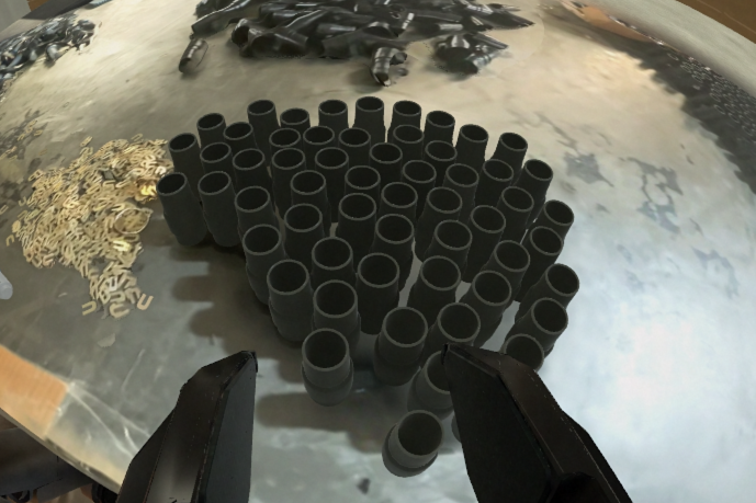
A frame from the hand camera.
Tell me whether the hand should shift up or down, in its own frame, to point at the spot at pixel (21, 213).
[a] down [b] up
[a] down
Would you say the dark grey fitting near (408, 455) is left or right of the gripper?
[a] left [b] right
[b] right
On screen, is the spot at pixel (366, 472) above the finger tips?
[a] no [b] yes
[a] no
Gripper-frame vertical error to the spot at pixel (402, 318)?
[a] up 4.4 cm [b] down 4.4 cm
[b] down 4.4 cm
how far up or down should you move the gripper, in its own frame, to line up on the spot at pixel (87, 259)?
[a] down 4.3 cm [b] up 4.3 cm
[a] down 4.3 cm
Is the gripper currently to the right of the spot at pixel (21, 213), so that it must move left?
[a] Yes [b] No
[a] Yes
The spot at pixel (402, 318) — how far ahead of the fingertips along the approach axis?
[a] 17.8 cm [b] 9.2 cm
[b] 9.2 cm
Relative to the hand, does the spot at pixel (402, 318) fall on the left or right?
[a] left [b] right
[b] right
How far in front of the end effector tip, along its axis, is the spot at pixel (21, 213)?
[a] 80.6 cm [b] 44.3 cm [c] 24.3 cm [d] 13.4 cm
[c] 24.3 cm
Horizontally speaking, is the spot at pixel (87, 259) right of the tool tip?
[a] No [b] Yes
[a] No
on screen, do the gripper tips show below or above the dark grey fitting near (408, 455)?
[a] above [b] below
[a] above
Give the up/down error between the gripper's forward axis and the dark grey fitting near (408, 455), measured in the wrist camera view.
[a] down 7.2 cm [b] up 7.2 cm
[a] down 7.2 cm
